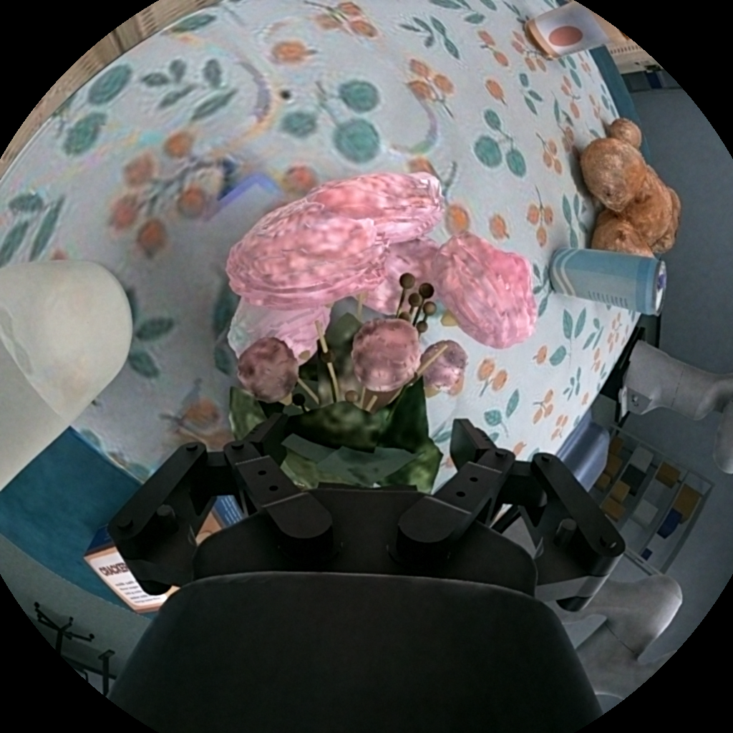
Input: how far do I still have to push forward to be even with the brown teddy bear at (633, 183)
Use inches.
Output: 3.3 in
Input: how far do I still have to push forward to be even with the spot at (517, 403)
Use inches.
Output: 6.3 in
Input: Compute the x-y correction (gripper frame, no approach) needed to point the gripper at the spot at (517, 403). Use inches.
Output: right by 6.8 in / down by 1.7 in
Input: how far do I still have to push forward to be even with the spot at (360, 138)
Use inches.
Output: 1.6 in
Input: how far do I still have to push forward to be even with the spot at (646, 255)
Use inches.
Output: 4.0 in
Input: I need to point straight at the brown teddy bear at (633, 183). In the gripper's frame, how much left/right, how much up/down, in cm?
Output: right by 29.8 cm / up by 23.0 cm
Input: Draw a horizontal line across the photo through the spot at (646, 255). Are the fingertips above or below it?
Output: below
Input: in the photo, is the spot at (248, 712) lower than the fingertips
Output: yep
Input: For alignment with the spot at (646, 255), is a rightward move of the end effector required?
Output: yep
